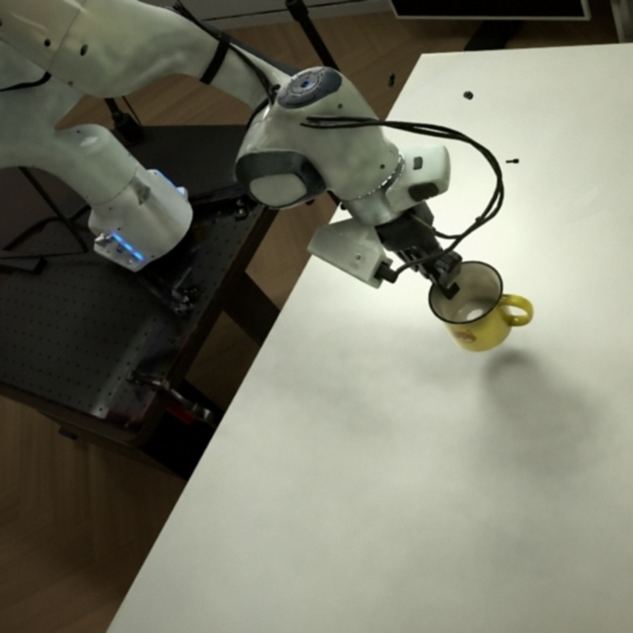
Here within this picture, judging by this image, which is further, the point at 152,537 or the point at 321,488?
the point at 152,537

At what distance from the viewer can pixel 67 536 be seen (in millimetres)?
2268

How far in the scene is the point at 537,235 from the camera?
1130 millimetres

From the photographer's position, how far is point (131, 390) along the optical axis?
126.5cm

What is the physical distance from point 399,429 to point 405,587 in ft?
0.709

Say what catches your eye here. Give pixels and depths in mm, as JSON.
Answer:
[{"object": "yellow cup", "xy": [475, 307], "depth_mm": 1036}]

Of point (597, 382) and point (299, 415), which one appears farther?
point (299, 415)

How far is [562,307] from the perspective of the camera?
3.429ft

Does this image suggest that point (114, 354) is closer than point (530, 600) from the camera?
No

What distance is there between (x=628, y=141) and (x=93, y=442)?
1761 millimetres

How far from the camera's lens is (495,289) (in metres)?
1.000

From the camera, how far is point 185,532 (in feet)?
3.740

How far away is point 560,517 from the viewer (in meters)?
0.896

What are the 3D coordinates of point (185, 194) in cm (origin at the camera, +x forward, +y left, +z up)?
(140.6, 24.3, 22.6)

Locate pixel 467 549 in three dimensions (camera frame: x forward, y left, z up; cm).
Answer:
(92.7, -18.4, -28.3)

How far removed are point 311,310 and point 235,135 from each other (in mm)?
478

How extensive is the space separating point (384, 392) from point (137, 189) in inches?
21.28

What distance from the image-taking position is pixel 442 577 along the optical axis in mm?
923
